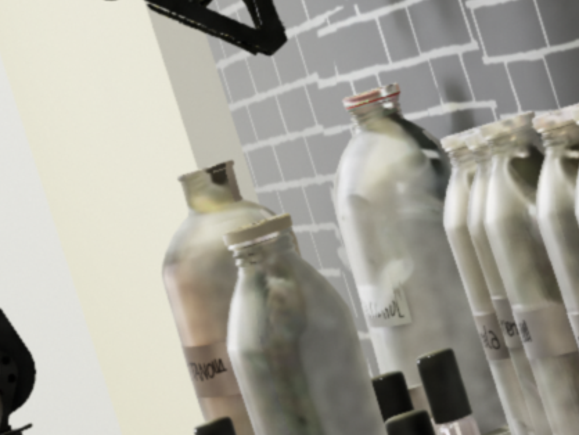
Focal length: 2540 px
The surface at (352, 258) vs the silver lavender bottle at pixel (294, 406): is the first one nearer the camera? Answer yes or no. no
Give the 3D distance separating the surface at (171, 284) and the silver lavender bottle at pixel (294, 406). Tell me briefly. Best guess: 0.45 m.
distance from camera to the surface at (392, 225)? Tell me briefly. 1.77 m, roughly.
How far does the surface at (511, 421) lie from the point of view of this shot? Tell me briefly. Somewhere near 1.64 m.
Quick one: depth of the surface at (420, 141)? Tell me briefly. 1.78 m or so.
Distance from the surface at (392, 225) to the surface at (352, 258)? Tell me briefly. Around 0.05 m.
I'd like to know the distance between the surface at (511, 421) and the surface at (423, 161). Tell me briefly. My estimate is 0.22 m.
